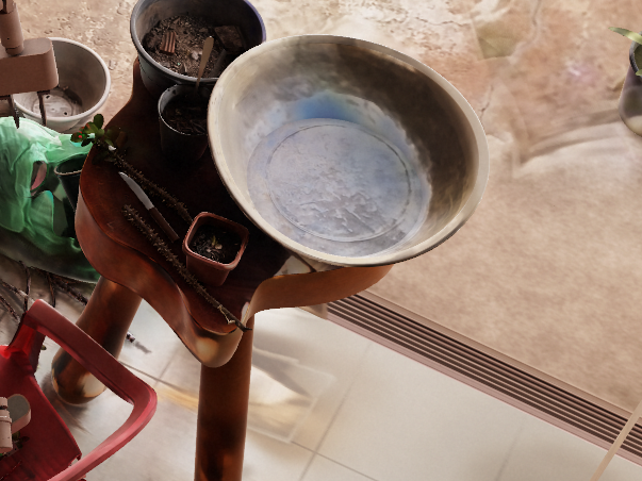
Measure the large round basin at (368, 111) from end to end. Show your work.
Real size ≈ 60.1 cm
Edges: (215, 85), (472, 214)
Apparent size = √((472 - 215)² + (214 - 85)²) = 288 px
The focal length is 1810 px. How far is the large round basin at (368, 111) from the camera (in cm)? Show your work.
Depth = focal length · real size / apparent size = 1810 · 60.1 / 288 = 377.7 cm
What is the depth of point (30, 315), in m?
3.95
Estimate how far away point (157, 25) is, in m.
4.03
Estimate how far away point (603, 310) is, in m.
4.85
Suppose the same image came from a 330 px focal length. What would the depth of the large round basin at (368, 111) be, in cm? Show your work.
Depth = focal length · real size / apparent size = 330 · 60.1 / 288 = 68.9 cm
